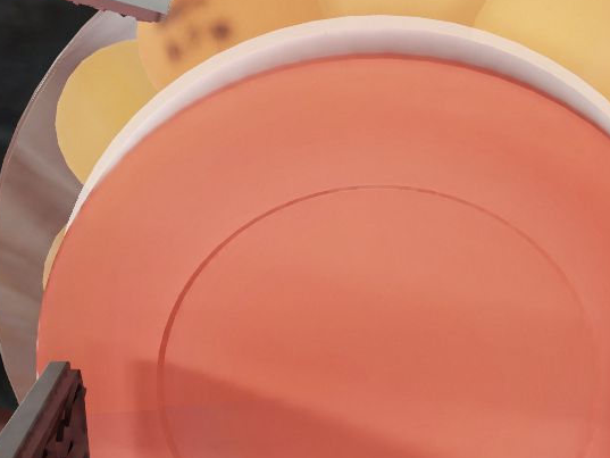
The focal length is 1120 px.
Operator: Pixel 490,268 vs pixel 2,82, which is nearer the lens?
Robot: Closer: pixel 490,268
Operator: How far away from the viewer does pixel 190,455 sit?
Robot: Somewhere near 8.3 in.
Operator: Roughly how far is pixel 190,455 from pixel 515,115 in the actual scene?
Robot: Around 3.4 in.
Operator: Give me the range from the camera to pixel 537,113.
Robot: It's about 7.2 in away.
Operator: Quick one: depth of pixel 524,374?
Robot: Pixel 524,374 sits about 7.9 in away.
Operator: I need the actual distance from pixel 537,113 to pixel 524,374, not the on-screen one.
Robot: About 1.9 in, straight-line.
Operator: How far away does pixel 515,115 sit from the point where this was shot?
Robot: 7.2 in, roughly.
